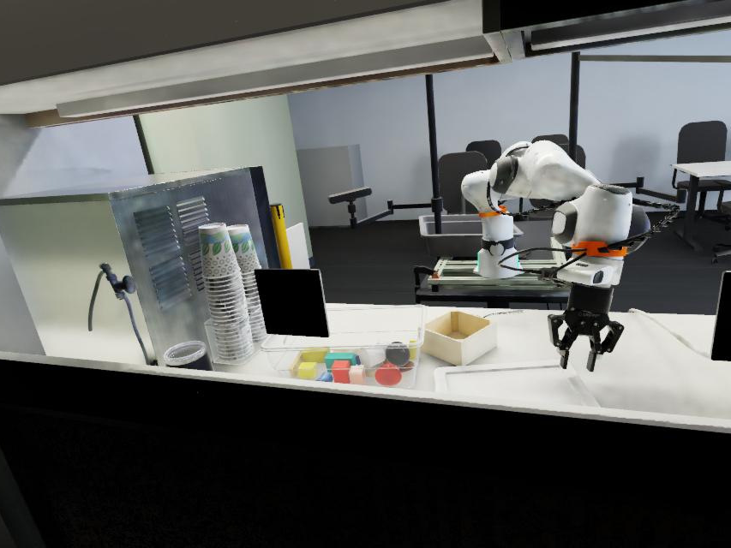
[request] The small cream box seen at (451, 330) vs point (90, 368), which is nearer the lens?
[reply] point (90, 368)
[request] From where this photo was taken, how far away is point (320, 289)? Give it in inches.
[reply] 26.8
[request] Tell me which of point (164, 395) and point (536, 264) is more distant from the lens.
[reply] point (536, 264)
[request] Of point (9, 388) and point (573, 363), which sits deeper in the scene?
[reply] point (9, 388)
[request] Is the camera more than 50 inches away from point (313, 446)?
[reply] No
